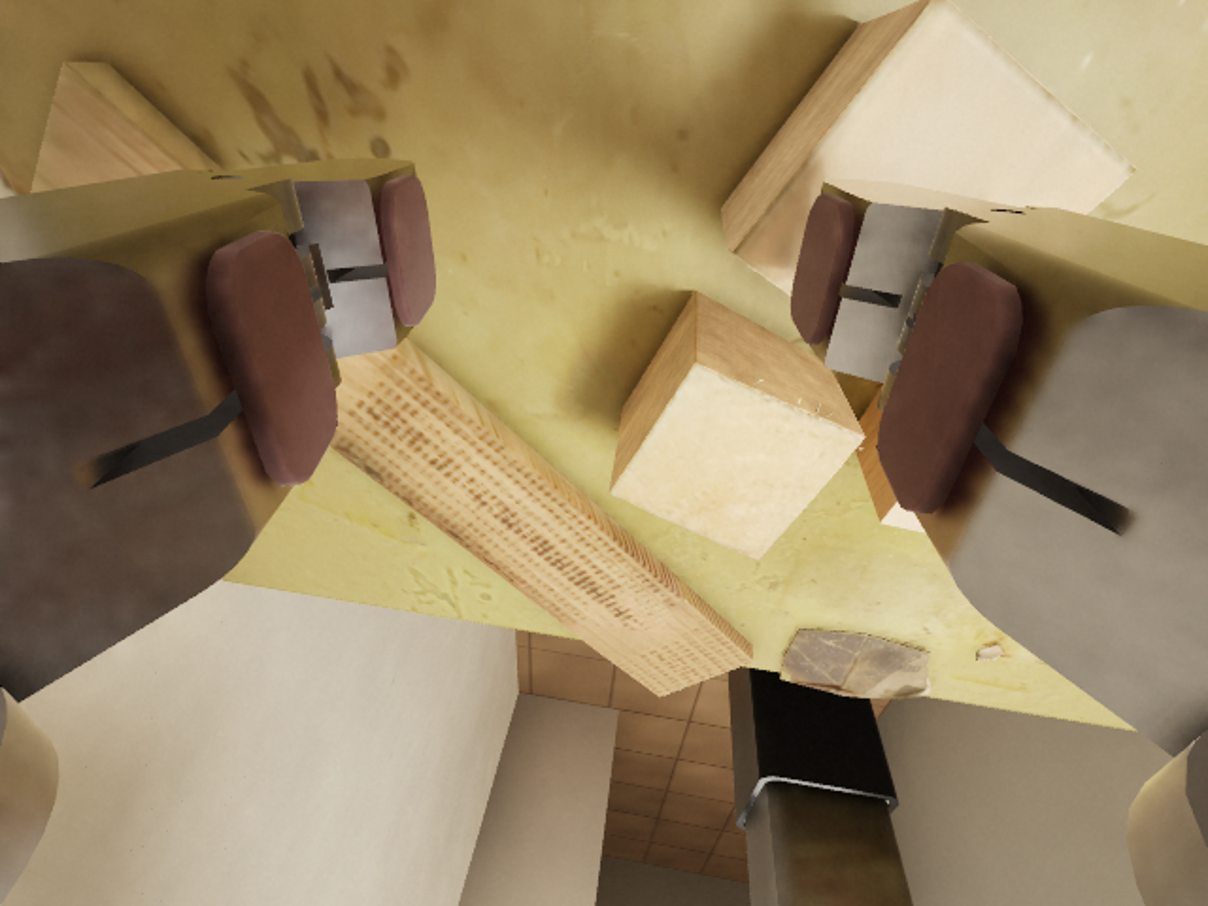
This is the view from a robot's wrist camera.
For my lab report, what is the width of the light wooden block near [746, 461]? In cm, please. Number only.
10.2
How far back from the lens is the light wooden block near [746, 461]? In cm, please. Number only.
22.0
Length of the straight line joining the brown ribbed wooden board near [553, 565] and the grey-brown sandpaper near [882, 669]? In cm, please. Number only.
26.0
